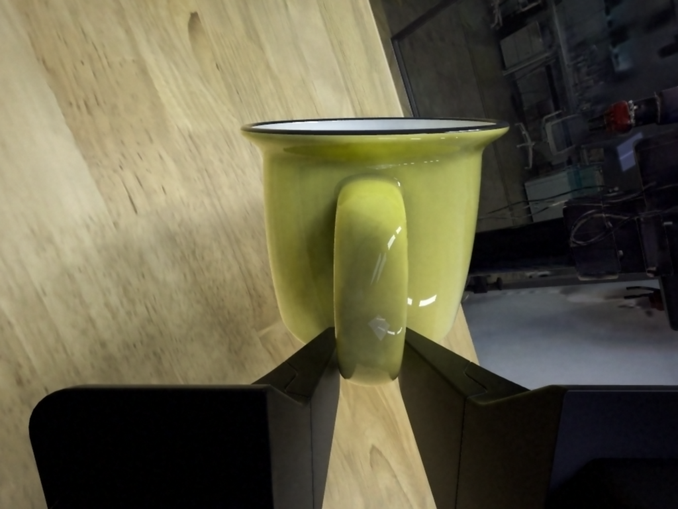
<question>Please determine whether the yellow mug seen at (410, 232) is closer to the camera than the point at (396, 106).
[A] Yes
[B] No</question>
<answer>[A]</answer>
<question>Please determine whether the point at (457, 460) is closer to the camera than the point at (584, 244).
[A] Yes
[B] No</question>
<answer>[A]</answer>
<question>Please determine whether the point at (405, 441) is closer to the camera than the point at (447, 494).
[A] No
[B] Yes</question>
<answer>[A]</answer>
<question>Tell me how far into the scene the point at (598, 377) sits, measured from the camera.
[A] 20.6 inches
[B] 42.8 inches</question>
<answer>[B]</answer>
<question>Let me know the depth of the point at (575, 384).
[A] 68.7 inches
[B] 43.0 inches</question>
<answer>[B]</answer>
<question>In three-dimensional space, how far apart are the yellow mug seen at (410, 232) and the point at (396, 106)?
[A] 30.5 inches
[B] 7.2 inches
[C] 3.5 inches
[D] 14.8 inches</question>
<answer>[D]</answer>
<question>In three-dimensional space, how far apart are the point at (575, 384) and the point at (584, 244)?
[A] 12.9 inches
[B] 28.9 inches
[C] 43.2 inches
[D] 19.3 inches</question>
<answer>[D]</answer>
